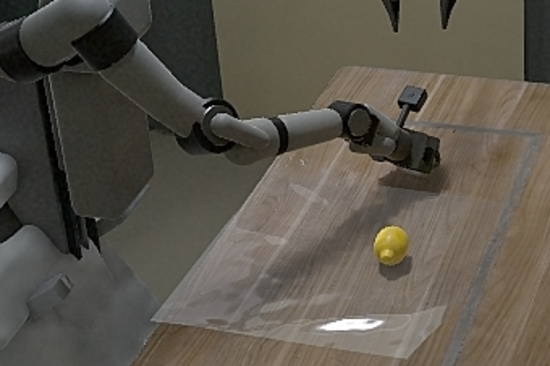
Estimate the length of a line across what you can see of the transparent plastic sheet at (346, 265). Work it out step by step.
Physical size ≈ 46.2 cm
Edge pixels: (208, 246), (470, 282)
Apparent size = √((470 − 208)² + (282 − 246)²) = 264 px
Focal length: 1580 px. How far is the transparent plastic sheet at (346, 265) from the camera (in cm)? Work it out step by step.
Distance = focal length × physical size / apparent size = 1580 × 46.2 / 264 = 276.5 cm
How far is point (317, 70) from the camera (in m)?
4.626
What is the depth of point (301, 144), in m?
2.599
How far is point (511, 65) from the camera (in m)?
4.474
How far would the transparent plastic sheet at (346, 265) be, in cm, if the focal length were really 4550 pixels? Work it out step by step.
Distance = focal length × physical size / apparent size = 4550 × 46.2 / 264 = 796.2 cm
